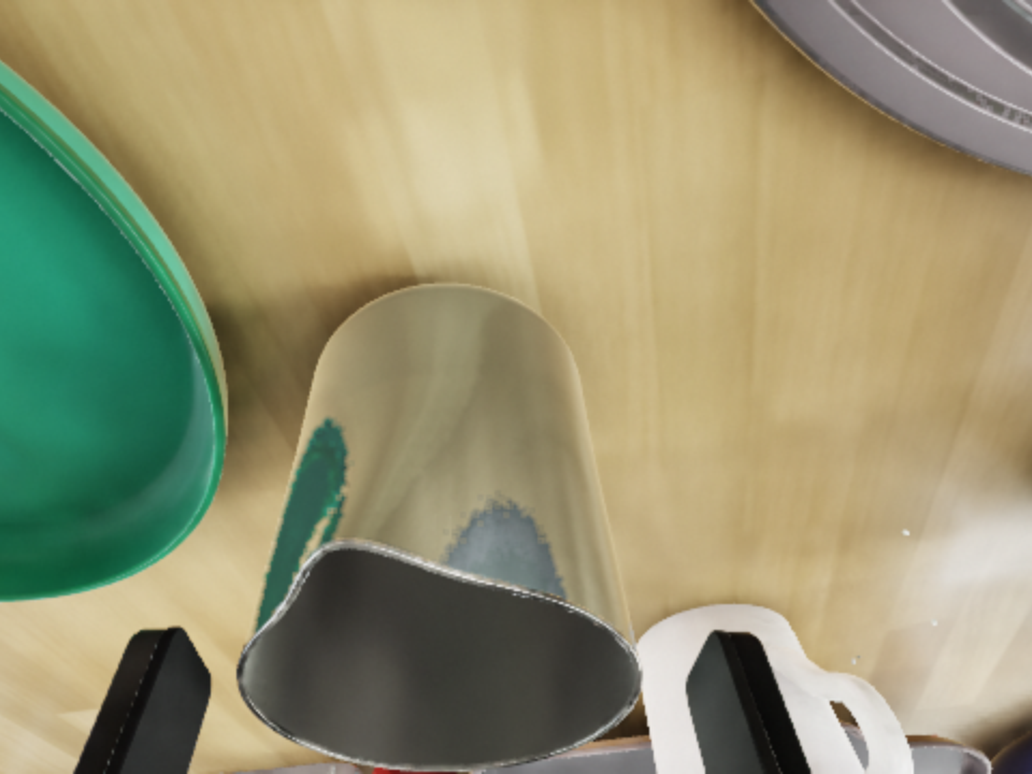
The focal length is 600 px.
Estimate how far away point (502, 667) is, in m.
0.135
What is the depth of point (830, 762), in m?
0.194
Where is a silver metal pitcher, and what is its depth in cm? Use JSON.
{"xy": [510, 633], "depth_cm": 14.0}
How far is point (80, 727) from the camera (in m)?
0.310
